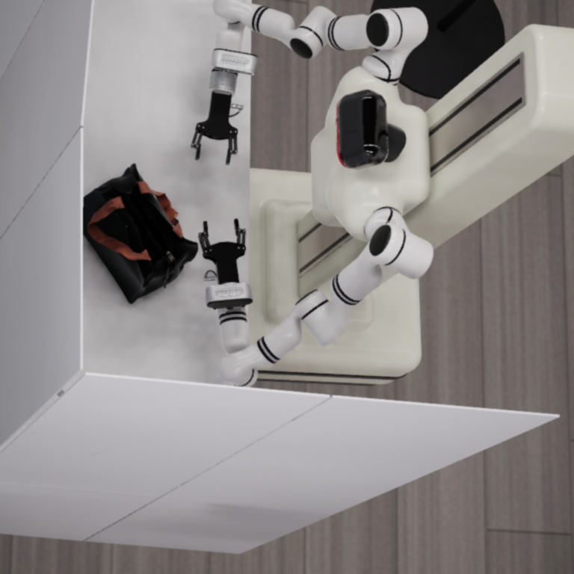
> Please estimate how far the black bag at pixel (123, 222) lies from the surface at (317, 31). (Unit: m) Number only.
0.57
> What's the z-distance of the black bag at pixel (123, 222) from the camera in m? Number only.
4.14
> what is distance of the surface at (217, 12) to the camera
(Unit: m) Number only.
4.28
